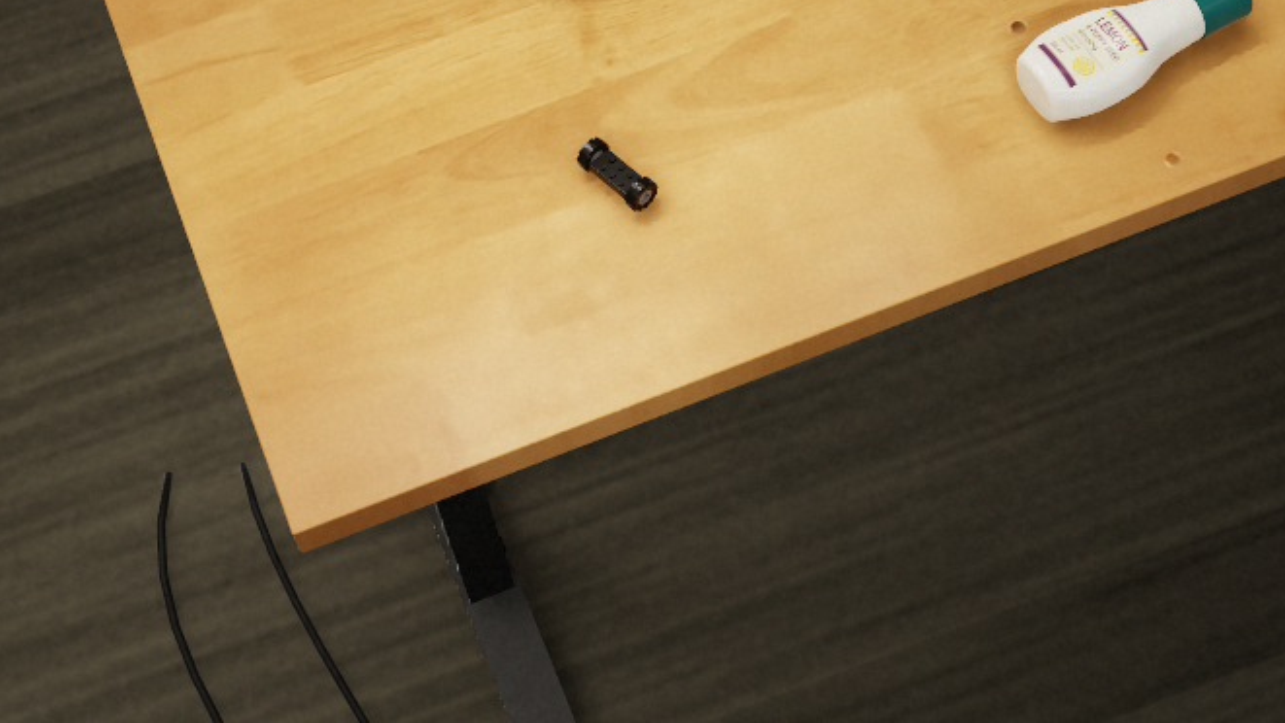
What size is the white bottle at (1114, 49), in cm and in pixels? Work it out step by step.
Real size ≈ 11.7 cm
Opposite edges: (1024, 95), (1199, 7)
Size in pixels = √((1199 − 1024)² + (95 − 7)²) = 196 px
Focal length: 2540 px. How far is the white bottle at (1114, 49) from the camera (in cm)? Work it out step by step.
Distance = focal length × real size / size in pixels = 2540 × 11.7 / 196 = 151.6 cm
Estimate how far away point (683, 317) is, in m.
1.472
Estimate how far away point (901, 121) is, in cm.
153.4
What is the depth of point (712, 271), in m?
1.487
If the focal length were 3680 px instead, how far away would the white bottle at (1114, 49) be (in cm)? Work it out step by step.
Distance = focal length × real size / size in pixels = 3680 × 11.7 / 196 = 219.7 cm
